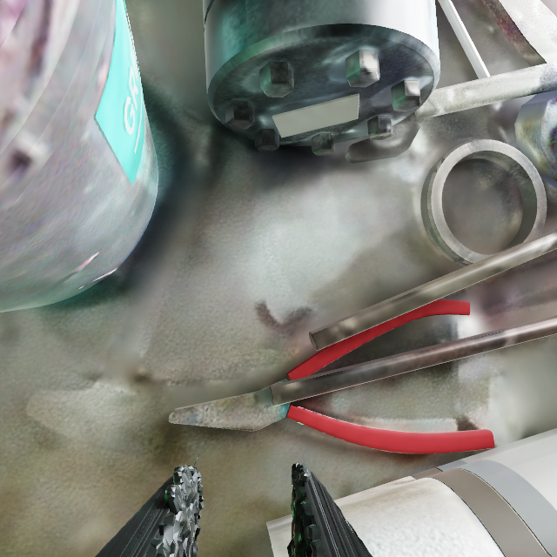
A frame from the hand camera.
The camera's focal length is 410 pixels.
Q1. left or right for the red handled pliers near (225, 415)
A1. Relative to the end effector, the red handled pliers near (225, 415) falls on the left.

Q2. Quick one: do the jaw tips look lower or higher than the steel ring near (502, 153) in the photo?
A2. The jaw tips are lower in the photo.

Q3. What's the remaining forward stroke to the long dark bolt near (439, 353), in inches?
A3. The forward offset of the long dark bolt near (439, 353) from the gripper's fingertips along the tool axis is 4 inches.

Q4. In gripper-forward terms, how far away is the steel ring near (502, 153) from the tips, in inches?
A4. Looking down the gripper's axis, the fingertips are behind the steel ring near (502, 153) by 5 inches.

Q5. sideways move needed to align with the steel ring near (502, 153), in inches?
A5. The arm's lateral step to align the jaws with the steel ring near (502, 153) is 5 inches right.

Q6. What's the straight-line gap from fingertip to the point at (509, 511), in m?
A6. The gap from the gripper tips to the point at (509, 511) is around 0.10 meters.

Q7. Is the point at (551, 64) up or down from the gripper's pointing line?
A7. In the gripper's frame, the vertical direction toward the point at (551, 64) is up.

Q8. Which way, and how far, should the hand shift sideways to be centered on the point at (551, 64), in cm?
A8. The lateral shift required before the jaws line up with the point at (551, 64) is 14 centimeters right.

